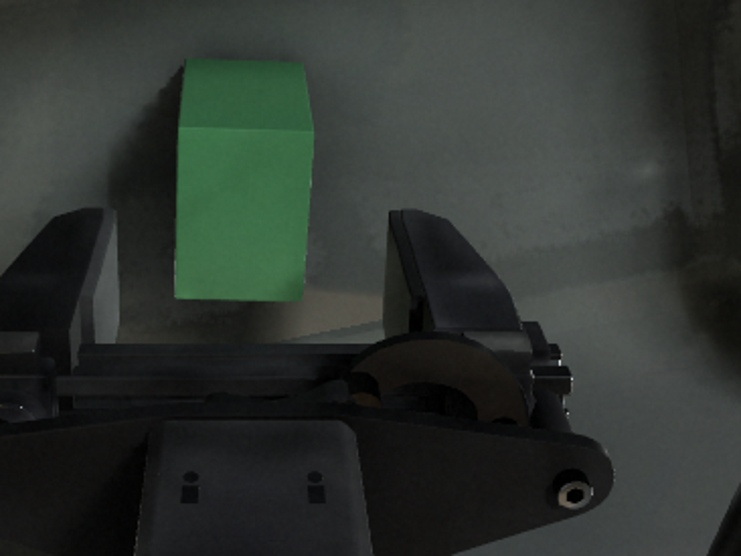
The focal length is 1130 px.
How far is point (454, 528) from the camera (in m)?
0.16
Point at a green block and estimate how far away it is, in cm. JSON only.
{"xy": [225, 180], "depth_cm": 21.8}
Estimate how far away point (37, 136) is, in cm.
25.5
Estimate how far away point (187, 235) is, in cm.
22.3
